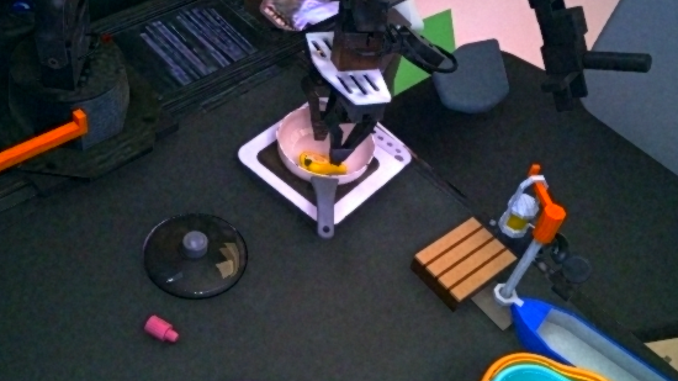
Is the bung at pixel <158, 332> out past 100 cm from the camera?
no
How much distance separates the camera from the lantern at pixel <509, 225>? No need to be exact. Answer in a sentence.
The z-distance from the camera to the lantern at pixel <509, 225> is 82 cm.
How far from the camera would you say the spot at pixel <12, 281> is? No need to be exact. Answer in a sentence.
The spot at pixel <12, 281> is at a depth of 79 cm.
How far are the slatted wooden block at pixel <470, 257> and the bung at pixel <158, 332> from each other? No need to be exact. Answer in a sentence.
Measured in 3D, the distance from the slatted wooden block at pixel <470, 257> to the bung at pixel <158, 332> is 36 cm.
Of the two, the spot at pixel <674, 186> and the spot at pixel <308, 366>, which one is farther back? Answer in a sentence.
Looking at the spot at pixel <674, 186> and the spot at pixel <308, 366>, the one further back is the spot at pixel <674, 186>.
